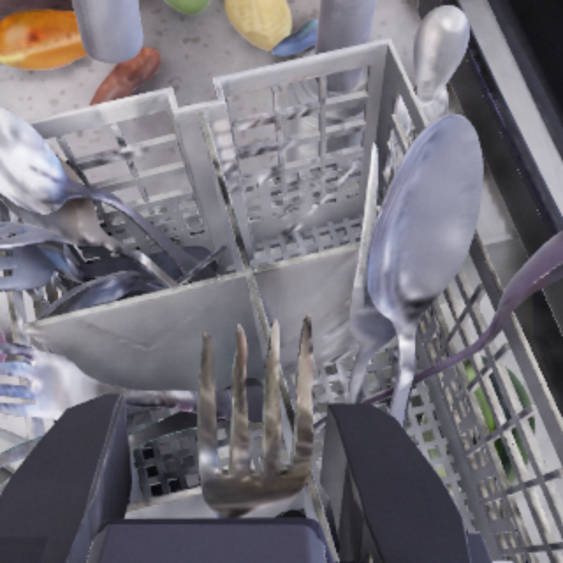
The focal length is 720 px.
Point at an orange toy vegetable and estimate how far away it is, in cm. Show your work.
Pixel: (55, 41)
Edges: (38, 9), (38, 69)
Size in the image = 69 - 9 = 60 px
True size ≈ 2.9 cm
Depth = focal length × true size / size in the image = 720 × 2.9 / 60 = 34.8 cm
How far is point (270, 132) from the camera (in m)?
0.37
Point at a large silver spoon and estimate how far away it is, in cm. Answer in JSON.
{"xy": [25, 182], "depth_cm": 22.7}
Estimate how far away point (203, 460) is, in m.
0.18
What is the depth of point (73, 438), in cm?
14.0
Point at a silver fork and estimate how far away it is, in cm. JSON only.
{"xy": [271, 486], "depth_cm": 18.7}
